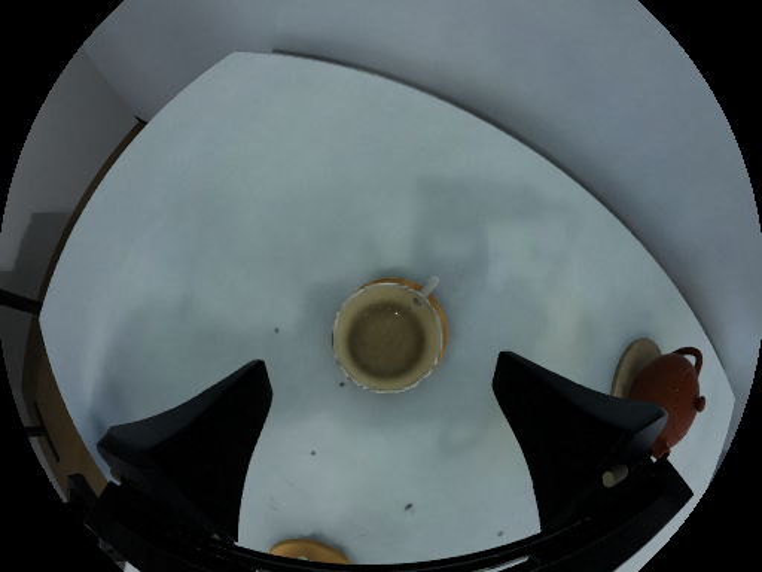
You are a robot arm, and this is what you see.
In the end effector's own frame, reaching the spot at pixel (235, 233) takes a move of 12 centimetres left, 5 centimetres up and 11 centimetres forward.
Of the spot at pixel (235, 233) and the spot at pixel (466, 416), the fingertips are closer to the spot at pixel (466, 416).
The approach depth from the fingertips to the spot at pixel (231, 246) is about 11 centimetres.
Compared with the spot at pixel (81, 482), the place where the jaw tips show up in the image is higher.
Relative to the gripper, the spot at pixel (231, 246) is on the left.
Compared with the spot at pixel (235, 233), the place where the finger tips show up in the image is lower.
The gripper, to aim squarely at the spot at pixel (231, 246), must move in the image up.
